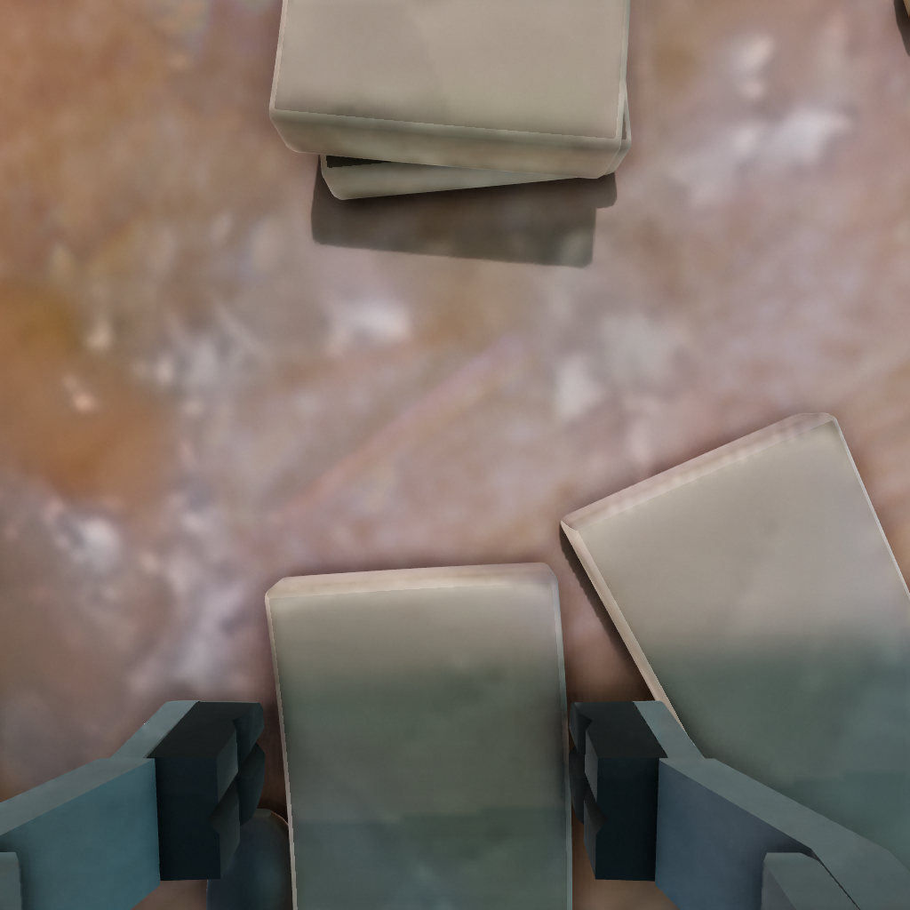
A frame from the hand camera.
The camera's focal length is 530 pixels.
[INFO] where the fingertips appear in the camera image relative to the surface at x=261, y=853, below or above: above
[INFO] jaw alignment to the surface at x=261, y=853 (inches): left: 1.2, down: 1.1
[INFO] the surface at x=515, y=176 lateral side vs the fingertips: right
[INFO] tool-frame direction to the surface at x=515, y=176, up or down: up
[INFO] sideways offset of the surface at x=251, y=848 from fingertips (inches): left: 1.3
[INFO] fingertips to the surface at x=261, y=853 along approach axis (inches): 0.3
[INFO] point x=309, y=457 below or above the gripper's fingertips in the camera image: above
